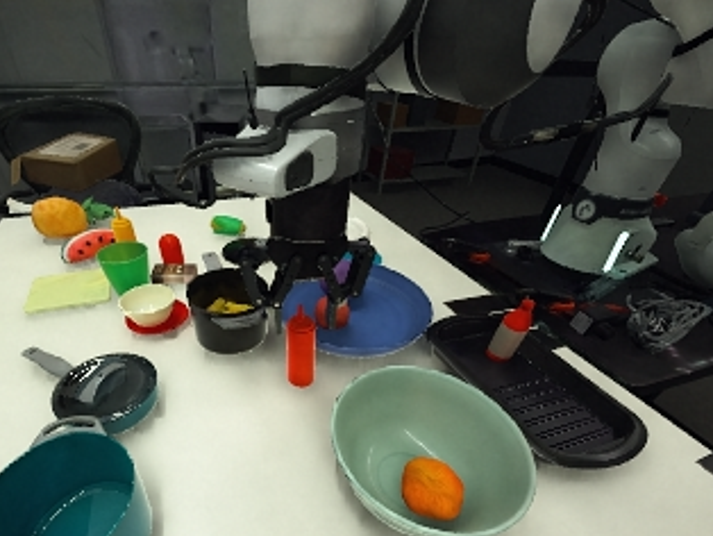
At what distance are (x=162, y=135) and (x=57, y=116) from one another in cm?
50.9

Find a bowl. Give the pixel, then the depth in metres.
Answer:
(375,441), 0.366 metres

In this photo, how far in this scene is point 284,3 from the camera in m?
0.248

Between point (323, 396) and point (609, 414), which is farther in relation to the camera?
point (609, 414)

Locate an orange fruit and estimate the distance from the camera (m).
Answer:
[425,475], 0.304 m

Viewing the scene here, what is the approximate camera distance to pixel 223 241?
77.0 cm

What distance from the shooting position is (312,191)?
12.13 inches

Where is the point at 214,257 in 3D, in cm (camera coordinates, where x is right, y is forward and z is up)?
(-23.6, 54.6, 1.0)

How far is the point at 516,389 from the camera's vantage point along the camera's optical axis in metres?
0.497

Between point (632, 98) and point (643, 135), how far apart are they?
6.2cm

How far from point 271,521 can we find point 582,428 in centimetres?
37.8

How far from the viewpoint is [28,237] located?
67.9cm

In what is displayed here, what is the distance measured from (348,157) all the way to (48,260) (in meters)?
0.677

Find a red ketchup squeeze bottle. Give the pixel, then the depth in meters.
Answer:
[300,328], 0.398 meters

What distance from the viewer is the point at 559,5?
264 millimetres

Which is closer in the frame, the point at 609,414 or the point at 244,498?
the point at 244,498

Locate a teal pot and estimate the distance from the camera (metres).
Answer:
(17, 530), 0.210 metres

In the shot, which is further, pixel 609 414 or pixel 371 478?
pixel 609 414

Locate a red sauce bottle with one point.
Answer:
[521, 316]

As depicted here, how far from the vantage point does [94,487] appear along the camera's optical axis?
270 millimetres

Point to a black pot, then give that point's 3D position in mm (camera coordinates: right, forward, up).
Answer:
(225, 332), at (-177, 433, -88)

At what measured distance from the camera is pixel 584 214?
82.1 cm

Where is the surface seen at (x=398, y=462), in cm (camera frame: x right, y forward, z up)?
(3.7, 35.6, -20.5)
